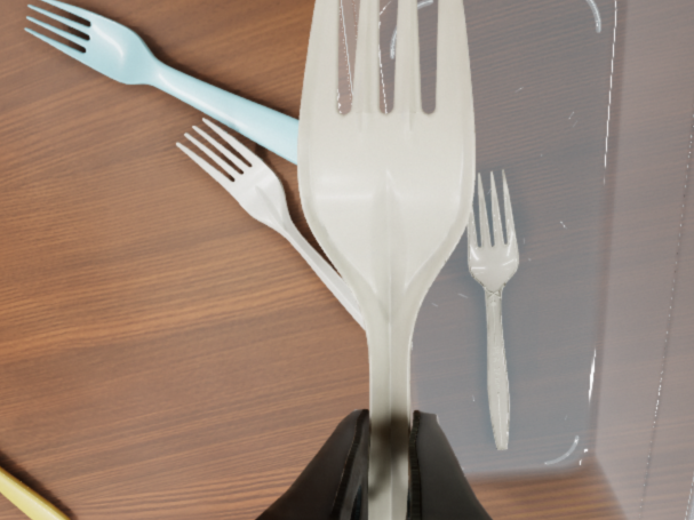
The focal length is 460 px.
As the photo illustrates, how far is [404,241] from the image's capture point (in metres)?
0.076

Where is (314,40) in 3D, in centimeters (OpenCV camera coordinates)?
(-0.4, -3.2, 7.3)

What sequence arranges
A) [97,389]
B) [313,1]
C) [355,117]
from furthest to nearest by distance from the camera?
[97,389]
[313,1]
[355,117]

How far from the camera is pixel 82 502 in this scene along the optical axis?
346 millimetres

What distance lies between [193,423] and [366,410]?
0.257 metres

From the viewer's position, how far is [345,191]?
0.070 metres

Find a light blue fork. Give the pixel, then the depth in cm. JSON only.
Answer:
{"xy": [121, 53], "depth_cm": 24.3}

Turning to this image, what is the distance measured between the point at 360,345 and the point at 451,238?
0.214 metres

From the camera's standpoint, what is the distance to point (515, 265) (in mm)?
237

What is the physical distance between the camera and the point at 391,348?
8.6 centimetres

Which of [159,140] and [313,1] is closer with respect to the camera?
[313,1]

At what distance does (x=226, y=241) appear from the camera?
269 mm

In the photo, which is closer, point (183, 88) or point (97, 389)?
point (183, 88)

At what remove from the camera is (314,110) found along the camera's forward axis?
7.0 centimetres

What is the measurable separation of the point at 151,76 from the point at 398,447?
218 mm

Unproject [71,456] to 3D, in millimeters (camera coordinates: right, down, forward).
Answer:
(-192, 141, 333)

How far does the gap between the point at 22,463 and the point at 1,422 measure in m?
0.036

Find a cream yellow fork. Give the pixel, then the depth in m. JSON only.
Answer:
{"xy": [48, 516], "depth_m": 0.342}

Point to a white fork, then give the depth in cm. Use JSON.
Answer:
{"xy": [415, 169], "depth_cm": 6.8}

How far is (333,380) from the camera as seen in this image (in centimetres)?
28.9
